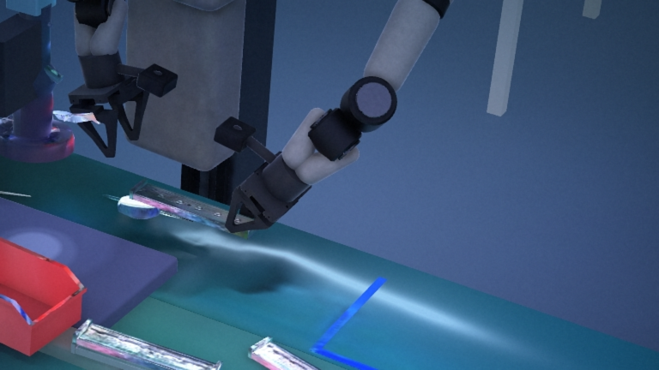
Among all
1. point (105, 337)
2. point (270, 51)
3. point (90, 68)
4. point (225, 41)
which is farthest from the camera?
point (270, 51)

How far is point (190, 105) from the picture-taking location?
2.480 metres

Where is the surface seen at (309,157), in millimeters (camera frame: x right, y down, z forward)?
(-26, -36, 2123)

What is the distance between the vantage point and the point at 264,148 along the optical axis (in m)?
2.152

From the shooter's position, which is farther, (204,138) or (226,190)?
(226,190)

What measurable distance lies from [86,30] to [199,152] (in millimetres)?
317

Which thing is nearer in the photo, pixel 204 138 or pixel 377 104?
pixel 377 104

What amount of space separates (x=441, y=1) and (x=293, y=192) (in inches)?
12.32

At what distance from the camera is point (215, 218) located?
7.289ft

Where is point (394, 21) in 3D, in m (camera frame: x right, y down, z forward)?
(0.083, -0.210, 2.125)

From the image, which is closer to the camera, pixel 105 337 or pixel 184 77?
pixel 105 337

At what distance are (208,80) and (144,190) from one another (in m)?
0.253

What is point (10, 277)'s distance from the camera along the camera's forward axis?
212.5 centimetres

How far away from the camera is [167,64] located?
2471 millimetres

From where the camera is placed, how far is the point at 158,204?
7.383 feet

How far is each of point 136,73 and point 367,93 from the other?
1.180ft

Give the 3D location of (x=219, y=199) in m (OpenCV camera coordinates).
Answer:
(-0.179, 0.023, 2.684)

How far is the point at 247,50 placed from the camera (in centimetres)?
257.2

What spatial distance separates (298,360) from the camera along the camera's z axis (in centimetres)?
207.2

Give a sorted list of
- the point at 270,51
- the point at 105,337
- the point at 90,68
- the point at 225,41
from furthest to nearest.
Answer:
the point at 270,51
the point at 225,41
the point at 90,68
the point at 105,337

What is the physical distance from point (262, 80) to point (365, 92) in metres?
0.584

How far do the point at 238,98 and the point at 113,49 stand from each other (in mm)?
308

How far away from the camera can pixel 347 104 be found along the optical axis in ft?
6.864
